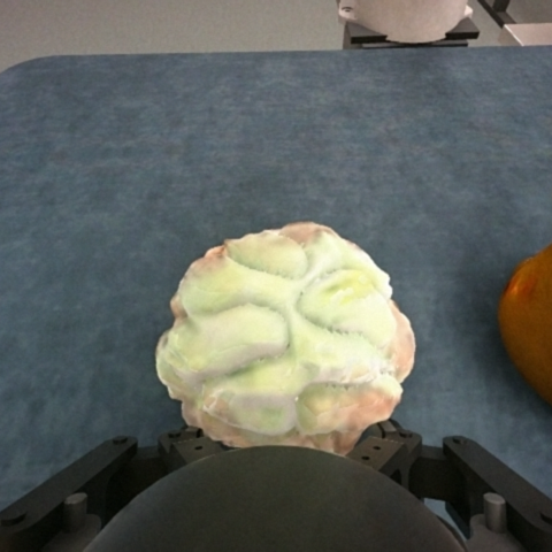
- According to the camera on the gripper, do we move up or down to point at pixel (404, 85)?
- up
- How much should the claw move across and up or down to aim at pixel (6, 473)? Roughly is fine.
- left 16 centimeters / down 3 centimeters
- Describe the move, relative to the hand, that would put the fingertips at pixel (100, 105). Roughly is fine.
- left 21 centimeters / up 28 centimeters / forward 17 centimeters
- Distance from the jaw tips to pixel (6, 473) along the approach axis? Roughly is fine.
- approx. 1 centimeter
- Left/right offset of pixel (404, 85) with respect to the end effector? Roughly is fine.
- right 12 centimeters
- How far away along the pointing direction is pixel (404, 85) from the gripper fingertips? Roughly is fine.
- approx. 18 centimeters
